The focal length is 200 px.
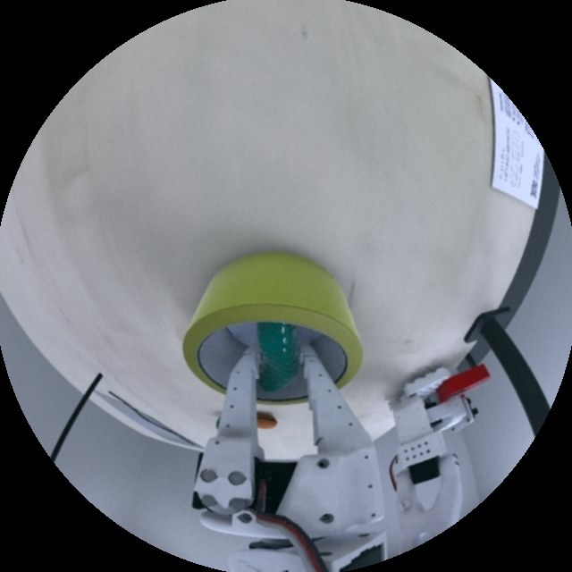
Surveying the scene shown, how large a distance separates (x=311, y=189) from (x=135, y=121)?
10.8 centimetres

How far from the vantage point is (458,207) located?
3.52 inches

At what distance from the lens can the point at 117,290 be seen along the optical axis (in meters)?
0.127

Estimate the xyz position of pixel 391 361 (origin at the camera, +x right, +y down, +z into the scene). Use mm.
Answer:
(111, 79, 181)

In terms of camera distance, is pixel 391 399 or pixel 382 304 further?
pixel 391 399

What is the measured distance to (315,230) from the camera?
10.4 cm

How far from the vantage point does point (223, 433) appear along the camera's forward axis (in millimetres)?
66

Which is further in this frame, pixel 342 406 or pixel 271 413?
pixel 271 413

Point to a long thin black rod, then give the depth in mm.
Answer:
(96, 383), 214 mm

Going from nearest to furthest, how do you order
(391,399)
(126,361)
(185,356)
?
(185,356) < (126,361) < (391,399)

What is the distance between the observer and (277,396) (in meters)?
0.126

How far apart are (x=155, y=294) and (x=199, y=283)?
0.140 feet

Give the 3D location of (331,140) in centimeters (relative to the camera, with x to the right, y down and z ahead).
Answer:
(2.1, -6.9, 7.6)

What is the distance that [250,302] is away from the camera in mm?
74

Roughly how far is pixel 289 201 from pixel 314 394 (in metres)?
0.094

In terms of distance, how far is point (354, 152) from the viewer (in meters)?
0.079

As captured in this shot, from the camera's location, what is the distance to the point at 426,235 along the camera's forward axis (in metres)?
0.103

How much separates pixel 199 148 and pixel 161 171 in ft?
0.083
